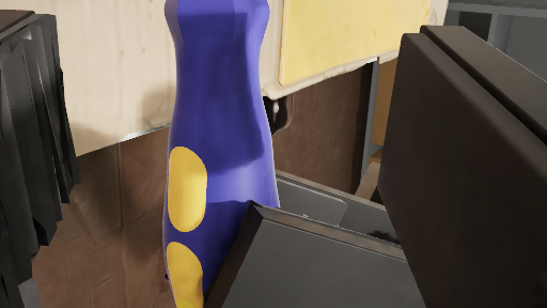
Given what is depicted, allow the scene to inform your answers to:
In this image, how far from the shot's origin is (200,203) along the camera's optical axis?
108mm

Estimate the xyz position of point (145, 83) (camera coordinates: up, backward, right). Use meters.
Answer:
(0.034, -0.252, -0.062)

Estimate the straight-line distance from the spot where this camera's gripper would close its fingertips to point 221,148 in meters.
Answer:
0.03

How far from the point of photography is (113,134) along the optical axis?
0.24 meters

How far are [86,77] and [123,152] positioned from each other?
1193 millimetres

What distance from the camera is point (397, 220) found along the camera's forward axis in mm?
76

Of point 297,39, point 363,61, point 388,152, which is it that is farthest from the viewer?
point 363,61

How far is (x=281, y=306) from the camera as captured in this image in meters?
0.11

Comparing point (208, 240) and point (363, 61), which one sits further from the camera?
point (363, 61)

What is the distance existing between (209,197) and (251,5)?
39 millimetres

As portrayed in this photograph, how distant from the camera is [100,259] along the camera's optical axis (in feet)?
4.55

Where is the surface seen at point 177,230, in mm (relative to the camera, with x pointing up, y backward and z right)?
(-16, -112, -21)

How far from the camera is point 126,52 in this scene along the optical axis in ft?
0.78

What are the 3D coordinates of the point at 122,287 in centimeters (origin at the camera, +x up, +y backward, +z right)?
(-38.0, -148.3, -43.2)

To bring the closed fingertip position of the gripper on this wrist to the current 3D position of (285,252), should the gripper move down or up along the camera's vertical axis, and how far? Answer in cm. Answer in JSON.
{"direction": "down", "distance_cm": 2.7}

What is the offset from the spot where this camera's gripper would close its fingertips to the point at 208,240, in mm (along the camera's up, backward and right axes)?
(-25, -28, -7)

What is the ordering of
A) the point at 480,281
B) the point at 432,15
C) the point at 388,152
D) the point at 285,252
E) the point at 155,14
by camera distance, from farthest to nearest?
the point at 432,15
the point at 155,14
the point at 285,252
the point at 388,152
the point at 480,281

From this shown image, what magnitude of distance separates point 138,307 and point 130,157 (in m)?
0.48

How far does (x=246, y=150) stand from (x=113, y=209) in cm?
135.6

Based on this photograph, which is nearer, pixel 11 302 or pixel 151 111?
pixel 11 302

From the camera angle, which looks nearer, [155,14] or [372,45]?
[155,14]

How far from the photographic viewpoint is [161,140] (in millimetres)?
1488

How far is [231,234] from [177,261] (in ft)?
0.05

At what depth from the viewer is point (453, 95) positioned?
0.06m

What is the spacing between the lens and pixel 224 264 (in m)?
0.11

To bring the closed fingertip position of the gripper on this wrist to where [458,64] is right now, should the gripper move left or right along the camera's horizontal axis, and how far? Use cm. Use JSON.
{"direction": "right", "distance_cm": 2.9}

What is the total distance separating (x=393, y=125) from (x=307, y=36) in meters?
0.30
